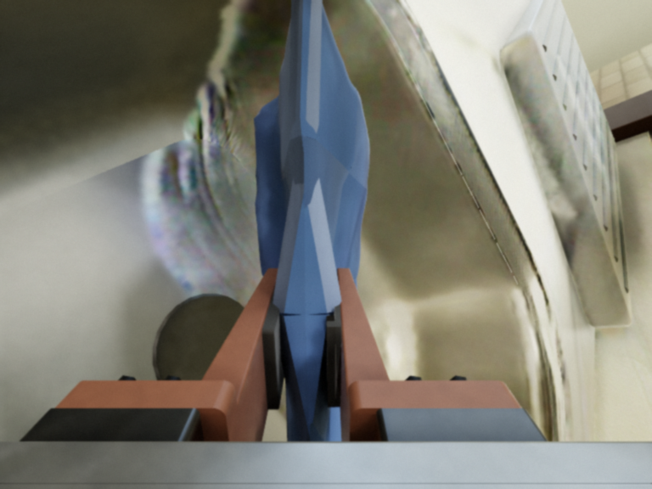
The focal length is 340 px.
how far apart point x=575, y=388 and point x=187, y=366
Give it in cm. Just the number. 35.7
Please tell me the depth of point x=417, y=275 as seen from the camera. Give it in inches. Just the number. 13.4
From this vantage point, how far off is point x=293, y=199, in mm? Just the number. 93
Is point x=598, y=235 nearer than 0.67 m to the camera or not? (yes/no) yes
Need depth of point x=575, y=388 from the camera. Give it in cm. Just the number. 33.2
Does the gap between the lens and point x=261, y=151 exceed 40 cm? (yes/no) no
